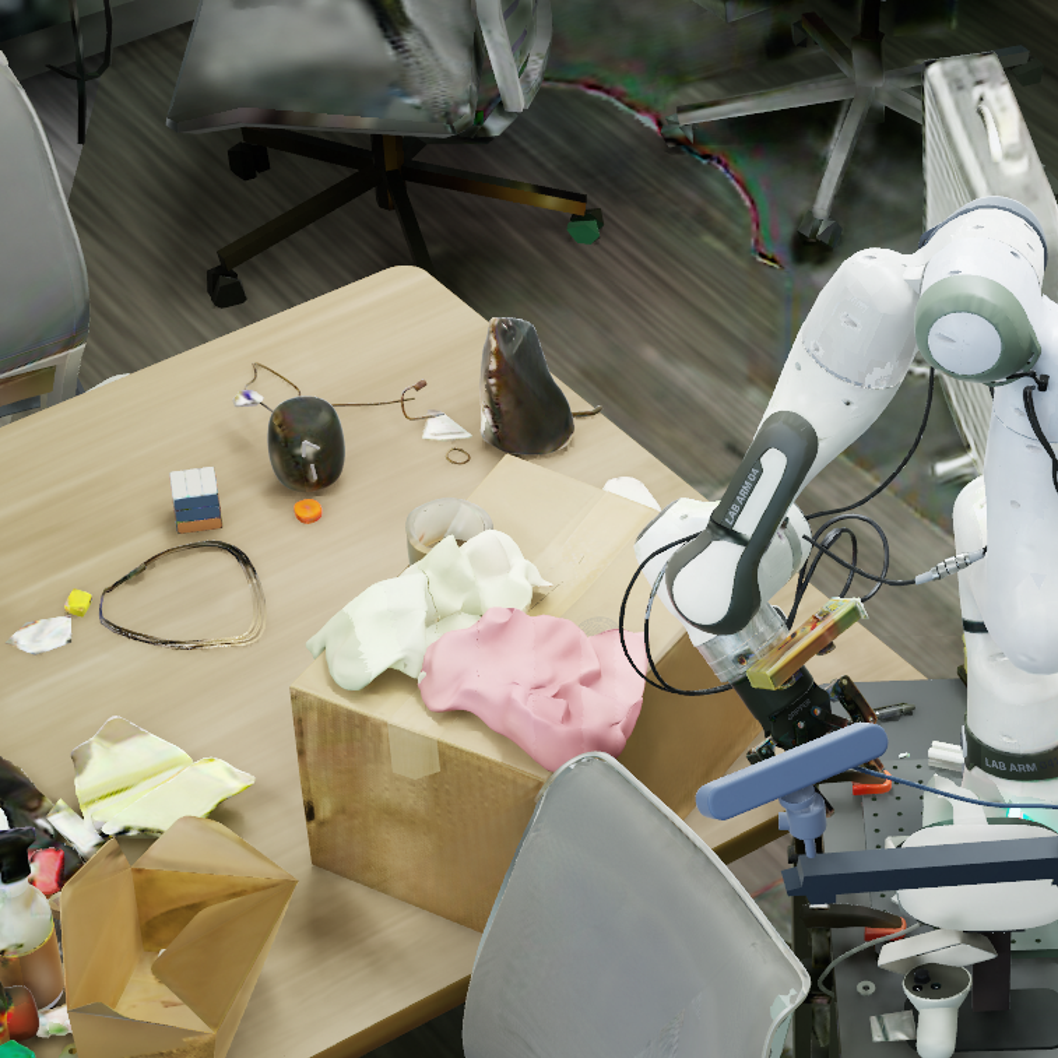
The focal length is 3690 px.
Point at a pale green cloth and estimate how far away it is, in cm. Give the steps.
Pixel: (503, 572)
Endpoints: (331, 676), (521, 553)
Span in the image = √((521 - 331)² + (676 - 553)²) = 226 px
Real span ≈ 25.4 cm
Distance = focal length × real span / span in the image = 3690 × 25.4 / 226 = 414.7 cm
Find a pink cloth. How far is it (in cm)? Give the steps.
Pixel: (484, 668)
Endpoints: (422, 667), (639, 711)
Span in the image = √((639 - 422)² + (711 - 667)²) = 221 px
Real span ≈ 23.7 cm
Distance = focal length × real span / span in the image = 3690 × 23.7 / 221 = 395.7 cm
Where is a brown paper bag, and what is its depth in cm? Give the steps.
Pixel: (119, 981)
Endpoints: (60, 909), (252, 989)
Span in the image = √((252 - 60)² + (989 - 909)²) = 208 px
Real span ≈ 21.7 cm
Distance = focal length × real span / span in the image = 3690 × 21.7 / 208 = 385.0 cm
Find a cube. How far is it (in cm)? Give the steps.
Pixel: (199, 505)
Endpoints: (191, 469), (200, 530)
Span in the image = √((200 - 191)² + (530 - 469)²) = 62 px
Real span ≈ 7.8 cm
Distance = focal length × real span / span in the image = 3690 × 7.8 / 62 = 464.2 cm
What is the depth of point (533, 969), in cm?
376.5
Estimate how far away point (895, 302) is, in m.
3.46
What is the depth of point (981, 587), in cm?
360.7
